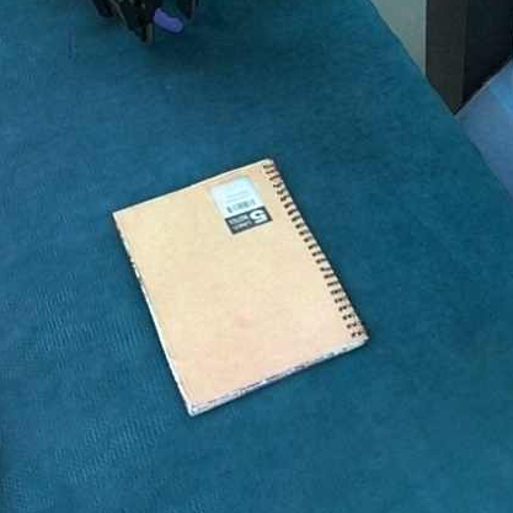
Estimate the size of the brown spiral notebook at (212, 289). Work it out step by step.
Physical size ≈ 14.9 cm
Edges: (152, 314), (319, 247)
Size in pixels = √((319 − 152)² + (314 − 247)²) = 180 px
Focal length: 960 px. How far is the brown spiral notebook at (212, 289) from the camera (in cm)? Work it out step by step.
Distance = focal length × physical size ÷ size in pixels = 960 × 14.9 ÷ 180 = 79.5 cm
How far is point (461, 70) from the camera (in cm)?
119.4
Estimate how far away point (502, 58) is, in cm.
118.3
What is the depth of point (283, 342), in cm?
74.9
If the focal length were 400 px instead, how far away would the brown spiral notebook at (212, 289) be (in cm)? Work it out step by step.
Distance = focal length × physical size ÷ size in pixels = 400 × 14.9 ÷ 180 = 33.1 cm
